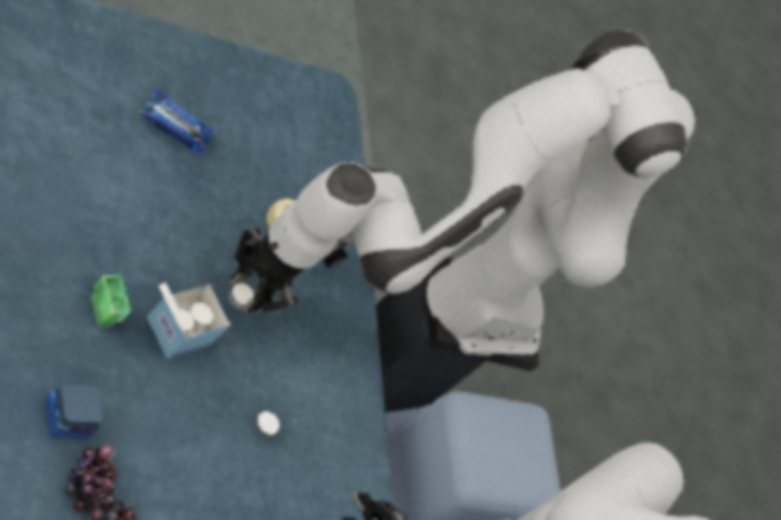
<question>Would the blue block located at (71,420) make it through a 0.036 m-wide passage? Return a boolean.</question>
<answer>False</answer>
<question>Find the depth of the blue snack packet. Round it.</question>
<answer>Approx. 3.1 m.</answer>
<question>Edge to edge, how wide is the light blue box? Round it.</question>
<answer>Approx. 0.1 m.</answer>
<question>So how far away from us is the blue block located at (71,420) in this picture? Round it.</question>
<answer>Approx. 2.7 m.</answer>
